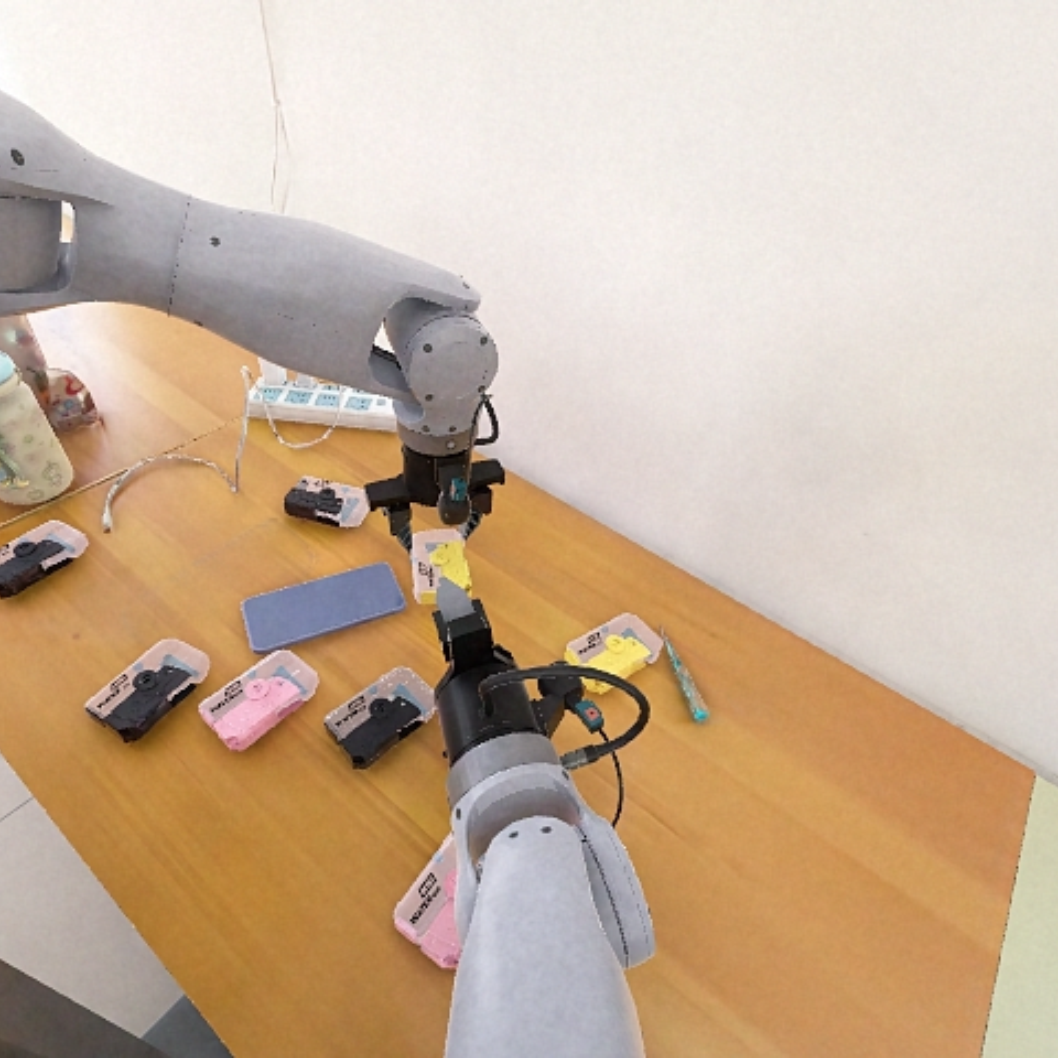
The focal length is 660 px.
- Which sits closer to the camera, the mobile phone at pixel (322,596) or the pink water gun at pixel (263,699), in this frame? Use a full sentence.
- Of the mobile phone at pixel (322,596) and the pink water gun at pixel (263,699), the shallower in depth is the pink water gun.
- I need the length of the mobile phone at pixel (322,596). Use a full sentence.
- In real life, the mobile phone at pixel (322,596) is about 158 millimetres long.
